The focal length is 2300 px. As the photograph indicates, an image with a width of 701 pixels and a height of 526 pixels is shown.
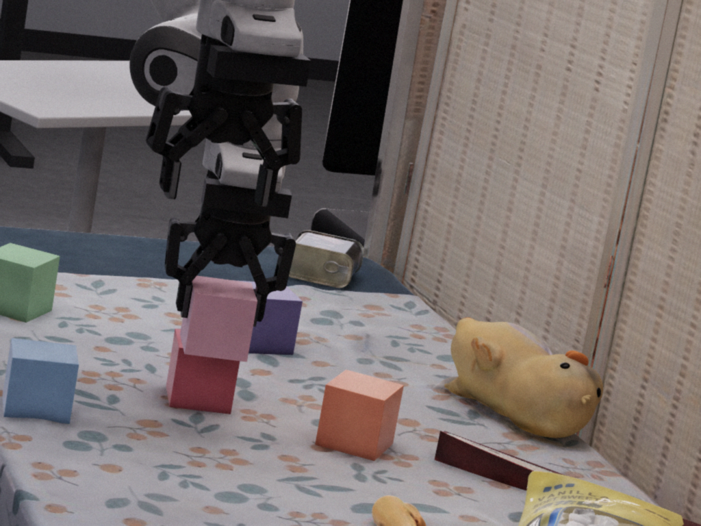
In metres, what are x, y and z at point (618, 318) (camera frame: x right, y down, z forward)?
(0.336, 0.070, 2.891)

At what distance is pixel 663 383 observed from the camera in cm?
280.9

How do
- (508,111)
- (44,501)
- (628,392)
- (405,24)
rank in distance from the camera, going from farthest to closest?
1. (405,24)
2. (508,111)
3. (628,392)
4. (44,501)

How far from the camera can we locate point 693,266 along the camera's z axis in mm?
2762

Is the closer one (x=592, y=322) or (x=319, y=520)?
(x=319, y=520)

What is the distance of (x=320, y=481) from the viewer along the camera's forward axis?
2432mm

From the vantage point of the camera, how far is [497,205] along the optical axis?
312.1cm

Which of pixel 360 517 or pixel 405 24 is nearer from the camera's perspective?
pixel 360 517

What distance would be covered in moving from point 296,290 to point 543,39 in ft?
1.550

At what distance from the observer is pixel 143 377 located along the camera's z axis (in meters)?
2.661

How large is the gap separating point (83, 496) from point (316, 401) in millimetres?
470

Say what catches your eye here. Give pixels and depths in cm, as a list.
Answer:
- pink cube (232, 327): 247.0 cm
- orange cube (354, 425): 251.9 cm
- blue cube (40, 393): 244.4 cm
- yellow plush toy (545, 390): 264.5 cm
- dark red slab (464, 448): 253.8 cm

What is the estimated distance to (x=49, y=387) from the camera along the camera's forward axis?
2444 millimetres

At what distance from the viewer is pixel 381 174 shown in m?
3.363

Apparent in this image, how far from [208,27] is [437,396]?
770 mm

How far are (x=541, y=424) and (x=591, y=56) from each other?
0.545 m

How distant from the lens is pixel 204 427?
2530 mm

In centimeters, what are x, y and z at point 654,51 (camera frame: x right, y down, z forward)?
(37.4, -26.0, 282.9)
